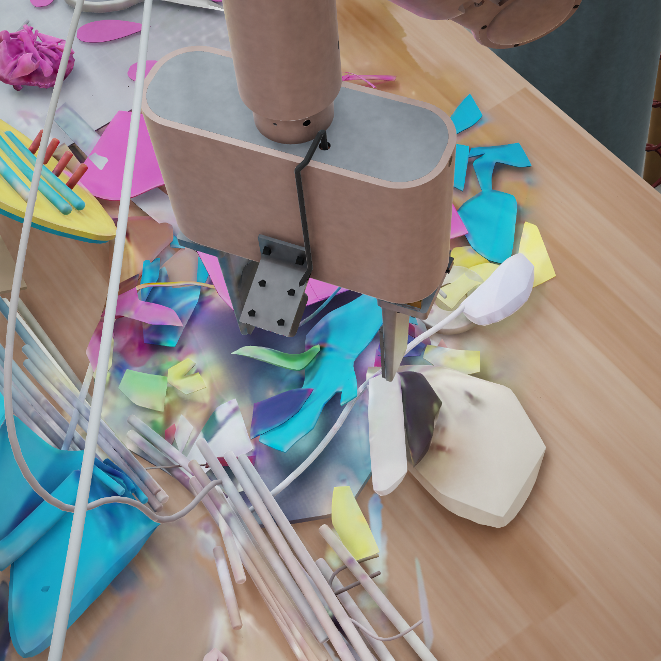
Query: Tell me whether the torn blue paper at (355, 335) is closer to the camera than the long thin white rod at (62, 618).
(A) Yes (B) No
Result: B
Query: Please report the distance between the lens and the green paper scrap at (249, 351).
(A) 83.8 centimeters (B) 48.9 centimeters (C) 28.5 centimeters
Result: A
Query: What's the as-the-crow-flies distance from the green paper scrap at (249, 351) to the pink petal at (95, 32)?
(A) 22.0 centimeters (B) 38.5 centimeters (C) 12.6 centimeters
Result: B
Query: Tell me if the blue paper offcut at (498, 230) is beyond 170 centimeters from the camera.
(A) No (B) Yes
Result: A
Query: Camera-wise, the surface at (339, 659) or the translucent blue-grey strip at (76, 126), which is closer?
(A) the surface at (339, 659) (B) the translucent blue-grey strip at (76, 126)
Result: A
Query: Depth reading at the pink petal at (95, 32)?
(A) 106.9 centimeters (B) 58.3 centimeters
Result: A
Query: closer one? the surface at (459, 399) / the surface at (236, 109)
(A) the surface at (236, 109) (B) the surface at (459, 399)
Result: A
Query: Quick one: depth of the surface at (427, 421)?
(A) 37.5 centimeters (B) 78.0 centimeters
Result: B
